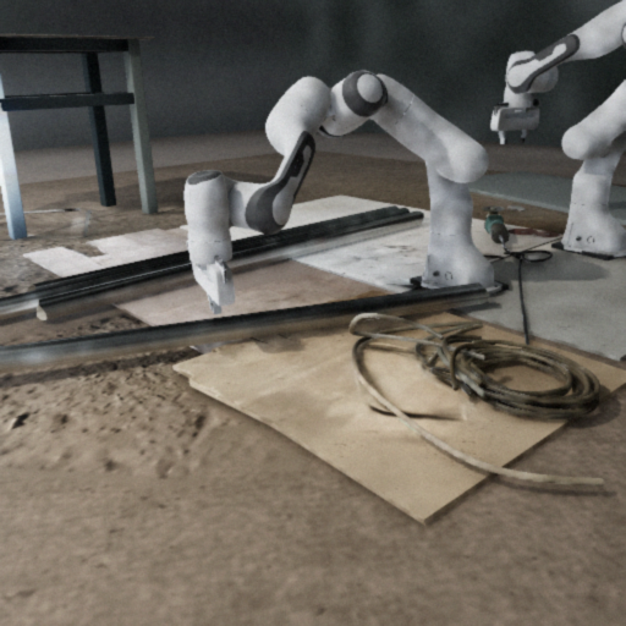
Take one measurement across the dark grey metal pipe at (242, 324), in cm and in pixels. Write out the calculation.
Physical span ≈ 5.3 cm
Endpoints: (241, 314), (245, 338)
Span in the image = sqrt((245 - 241)^2 + (338 - 314)^2) = 24 px
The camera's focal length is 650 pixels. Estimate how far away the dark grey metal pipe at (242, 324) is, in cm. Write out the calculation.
Depth = focal length * physical span / span in the image = 650 * 5.3 / 24 = 143.5 cm
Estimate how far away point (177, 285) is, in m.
1.814
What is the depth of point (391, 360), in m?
1.326
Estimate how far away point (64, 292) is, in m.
1.681
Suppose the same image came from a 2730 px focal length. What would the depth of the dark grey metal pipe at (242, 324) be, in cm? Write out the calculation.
Depth = focal length * physical span / span in the image = 2730 * 5.3 / 24 = 602.9 cm
